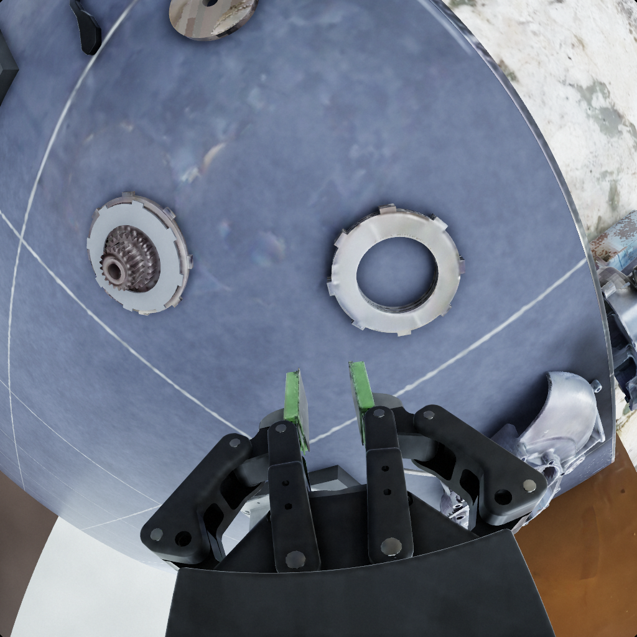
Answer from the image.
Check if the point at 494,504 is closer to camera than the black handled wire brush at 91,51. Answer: yes
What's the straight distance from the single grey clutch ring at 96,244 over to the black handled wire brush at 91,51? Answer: Just about 17.3cm.
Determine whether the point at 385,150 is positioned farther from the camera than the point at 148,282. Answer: no
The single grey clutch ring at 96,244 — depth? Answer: That's 22.2cm.
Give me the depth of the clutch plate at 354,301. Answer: The camera is 23.3cm from the clutch plate at 354,301.
